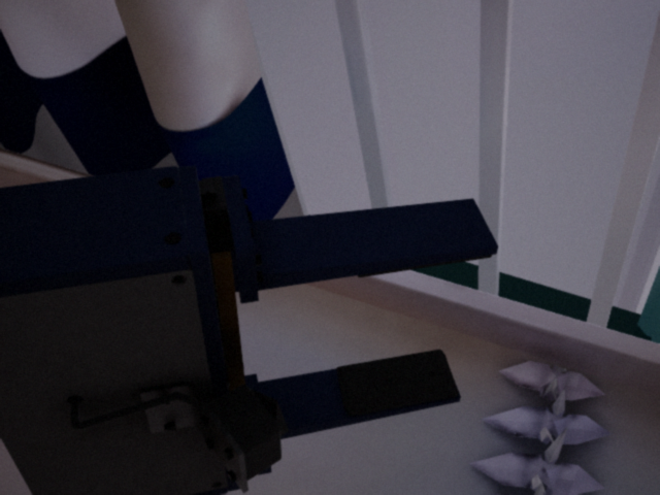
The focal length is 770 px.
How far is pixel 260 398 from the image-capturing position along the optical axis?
0.914ft

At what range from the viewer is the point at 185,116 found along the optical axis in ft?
2.248

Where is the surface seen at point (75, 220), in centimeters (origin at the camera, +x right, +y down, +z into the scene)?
(-8.0, -0.9, 24.2)

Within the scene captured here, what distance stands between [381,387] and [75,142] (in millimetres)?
617

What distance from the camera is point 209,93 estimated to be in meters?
0.677

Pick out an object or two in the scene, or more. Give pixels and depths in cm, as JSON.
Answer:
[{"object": "paper crane", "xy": [508, 467], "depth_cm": 49.6}]

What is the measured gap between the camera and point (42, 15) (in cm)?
70.4

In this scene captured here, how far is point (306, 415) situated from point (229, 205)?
122mm

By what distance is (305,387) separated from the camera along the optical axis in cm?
34.6

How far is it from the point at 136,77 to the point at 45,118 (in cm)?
24.7

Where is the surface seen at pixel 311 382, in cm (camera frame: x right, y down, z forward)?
(-0.8, 6.1, 34.8)

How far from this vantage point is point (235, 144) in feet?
2.437

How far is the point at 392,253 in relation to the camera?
269 mm

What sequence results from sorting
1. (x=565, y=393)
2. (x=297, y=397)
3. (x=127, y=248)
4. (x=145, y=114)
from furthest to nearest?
(x=145, y=114)
(x=565, y=393)
(x=297, y=397)
(x=127, y=248)

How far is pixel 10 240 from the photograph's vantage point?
236 mm

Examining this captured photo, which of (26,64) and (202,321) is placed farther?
(26,64)

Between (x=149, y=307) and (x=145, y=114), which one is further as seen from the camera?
(x=145, y=114)
